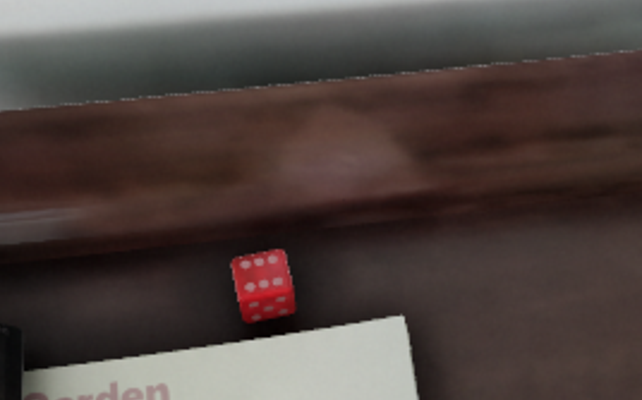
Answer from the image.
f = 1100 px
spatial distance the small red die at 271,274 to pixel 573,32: 13.7 cm
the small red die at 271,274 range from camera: 28.7 cm
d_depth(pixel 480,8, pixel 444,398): 5.9 cm
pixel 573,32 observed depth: 35.2 cm
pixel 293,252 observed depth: 30.7 cm
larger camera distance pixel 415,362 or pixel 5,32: pixel 5,32
